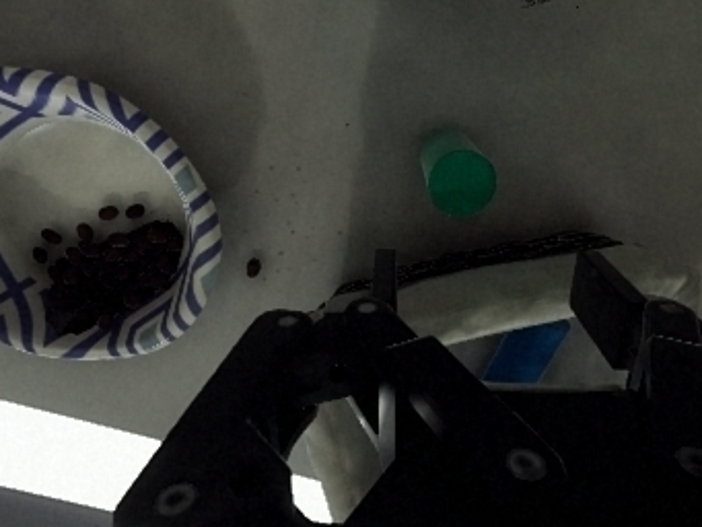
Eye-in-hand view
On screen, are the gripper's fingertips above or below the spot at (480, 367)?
above
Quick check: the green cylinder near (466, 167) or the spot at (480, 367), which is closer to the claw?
the green cylinder near (466, 167)
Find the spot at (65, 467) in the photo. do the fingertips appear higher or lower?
higher
